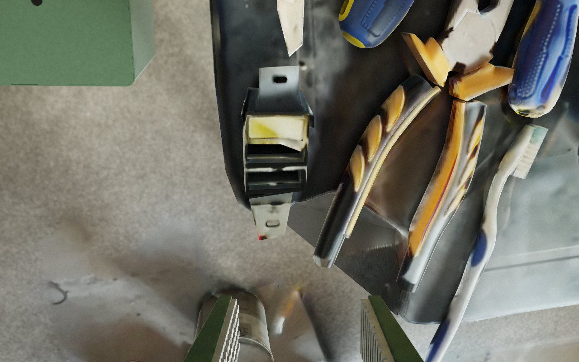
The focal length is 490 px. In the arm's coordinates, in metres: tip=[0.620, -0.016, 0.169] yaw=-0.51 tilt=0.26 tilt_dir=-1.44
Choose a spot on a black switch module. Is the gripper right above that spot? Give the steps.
Black switch module: at (278, 117)
Where the gripper would land: (272, 228)
Offset right in the picture ~ 0.002 m
Offset up in the picture ~ 0.064 m
Picture right, in the arm's axes = (cos(yaw), sin(yaw)) = (cos(-0.51), sin(-0.51)) = (0.873, -0.488)
Picture up, in the arm's axes = (-sin(yaw), cos(yaw)) = (0.488, 0.873)
Move = offset right * picture right + offset up * picture up = 0.002 * (0.873, -0.488) + 0.064 * (0.488, 0.873) = (0.033, 0.055) m
Target = tip + move = (0.620, -0.016) + (0.033, 0.055) = (0.653, 0.039) m
Length of the move = sqrt(0.033**2 + 0.055**2) = 0.064 m
Lined up (within 0.02 m)? 0.064 >= 0.02, so no
